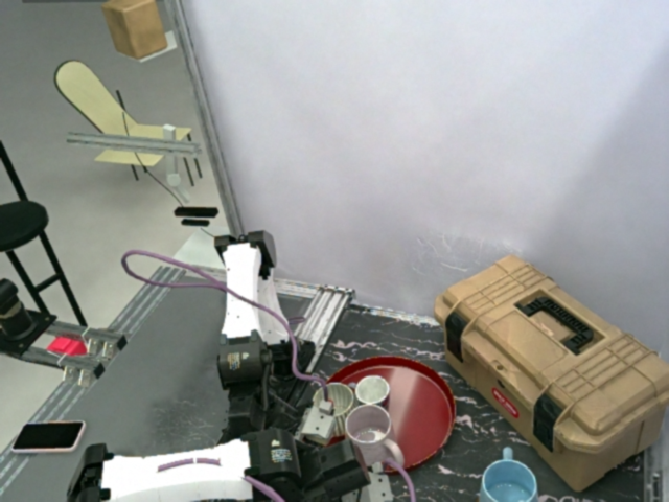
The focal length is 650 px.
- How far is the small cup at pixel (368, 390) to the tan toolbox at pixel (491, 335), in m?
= 0.30
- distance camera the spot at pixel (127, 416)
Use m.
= 1.48
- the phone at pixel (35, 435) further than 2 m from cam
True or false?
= false
